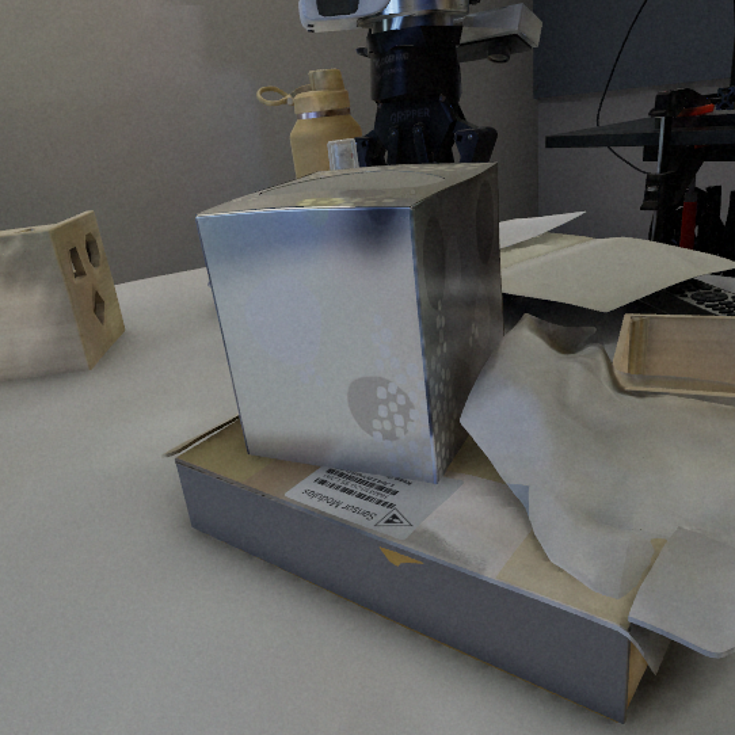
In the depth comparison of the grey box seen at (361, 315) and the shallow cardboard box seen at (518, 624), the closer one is the shallow cardboard box.
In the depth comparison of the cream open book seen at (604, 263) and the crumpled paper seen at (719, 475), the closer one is the crumpled paper.
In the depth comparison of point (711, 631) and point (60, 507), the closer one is point (711, 631).
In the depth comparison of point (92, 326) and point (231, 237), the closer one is point (231, 237).
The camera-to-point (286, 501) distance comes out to 312mm.
